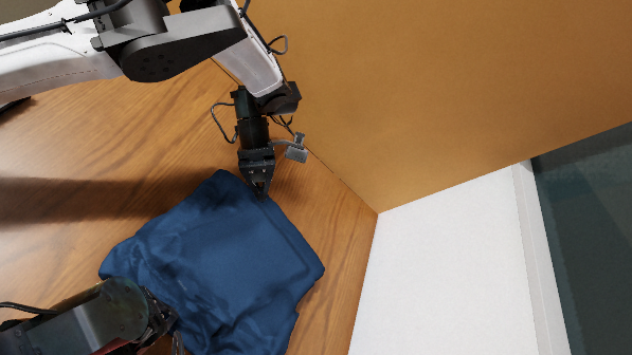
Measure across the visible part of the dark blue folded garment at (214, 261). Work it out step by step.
Physical span ~ 28.5 cm
Endpoints: (159, 215), (293, 328)
Apparent span = sqrt((293 - 159)**2 + (328 - 215)**2) = 175 px
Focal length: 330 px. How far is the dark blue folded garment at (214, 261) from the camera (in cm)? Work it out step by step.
Depth = focal length * physical span / apparent span = 330 * 28.5 / 175 = 53.7 cm
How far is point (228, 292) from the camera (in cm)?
50.7
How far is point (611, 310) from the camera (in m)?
0.490
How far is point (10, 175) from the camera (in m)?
0.454
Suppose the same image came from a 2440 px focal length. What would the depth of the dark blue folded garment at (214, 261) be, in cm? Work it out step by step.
Depth = focal length * physical span / apparent span = 2440 * 28.5 / 175 = 397.4 cm
